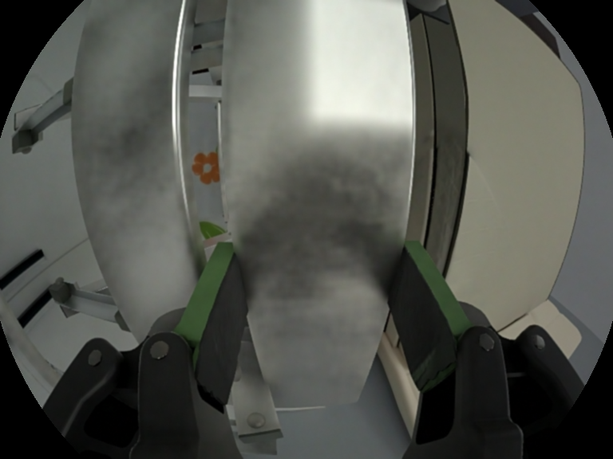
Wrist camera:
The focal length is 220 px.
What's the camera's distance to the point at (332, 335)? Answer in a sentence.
It's roughly 8.0 centimeters from the lens.
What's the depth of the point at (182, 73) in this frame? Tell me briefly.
Approximately 4.5 centimeters.
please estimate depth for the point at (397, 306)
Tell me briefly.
About 6.7 centimeters from the camera.
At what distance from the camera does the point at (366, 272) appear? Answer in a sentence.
It's roughly 6.9 centimeters from the lens.
